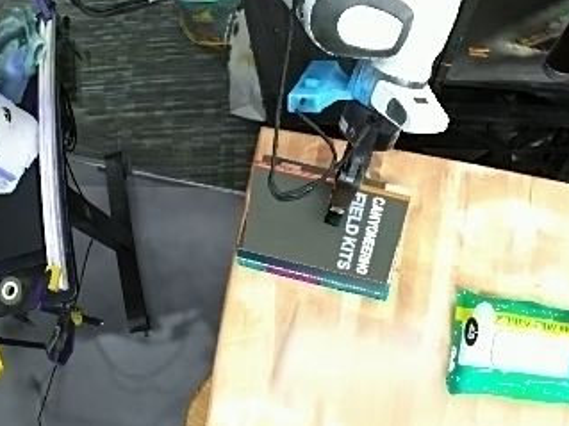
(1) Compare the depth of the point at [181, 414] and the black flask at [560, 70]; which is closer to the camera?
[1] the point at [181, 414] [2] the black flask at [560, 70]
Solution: 2
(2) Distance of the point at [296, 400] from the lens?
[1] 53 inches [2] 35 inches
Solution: 2
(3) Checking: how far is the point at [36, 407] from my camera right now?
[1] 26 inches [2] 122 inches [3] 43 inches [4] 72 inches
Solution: 4
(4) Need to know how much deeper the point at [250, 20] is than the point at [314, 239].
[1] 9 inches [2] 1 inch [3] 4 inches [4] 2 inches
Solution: 1
